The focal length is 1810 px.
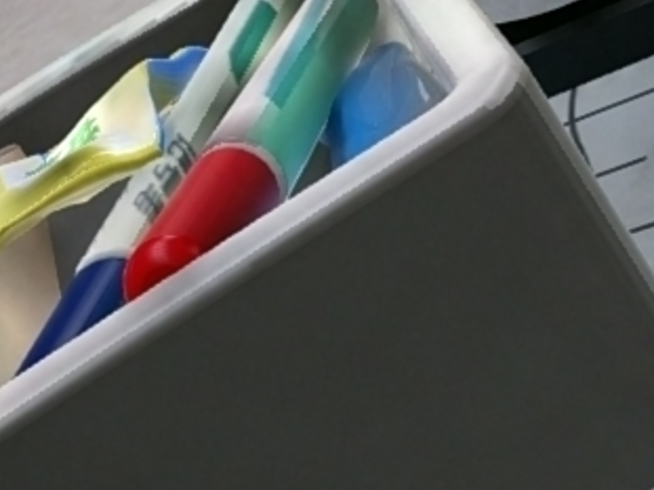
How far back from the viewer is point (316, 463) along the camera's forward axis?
23.0cm

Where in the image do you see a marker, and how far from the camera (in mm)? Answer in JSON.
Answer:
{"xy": [343, 7], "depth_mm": 328}

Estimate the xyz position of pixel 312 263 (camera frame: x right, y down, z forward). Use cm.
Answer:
(-0.2, 0.2, 21.6)

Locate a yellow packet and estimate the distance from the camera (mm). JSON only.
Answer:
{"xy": [76, 162], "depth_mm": 282}

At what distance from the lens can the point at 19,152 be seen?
0.363 metres

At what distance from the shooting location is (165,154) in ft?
0.932

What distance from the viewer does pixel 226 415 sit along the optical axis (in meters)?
0.223

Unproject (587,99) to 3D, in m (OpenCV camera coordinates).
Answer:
(0.095, -0.053, 0.658)

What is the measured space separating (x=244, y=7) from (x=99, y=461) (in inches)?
5.47

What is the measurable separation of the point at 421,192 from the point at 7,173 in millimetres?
113

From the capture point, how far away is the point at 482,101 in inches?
8.35

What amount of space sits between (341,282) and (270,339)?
0.037 feet

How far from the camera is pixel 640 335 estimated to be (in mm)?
230

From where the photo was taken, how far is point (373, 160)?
0.215 metres

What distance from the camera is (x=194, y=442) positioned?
0.736 ft
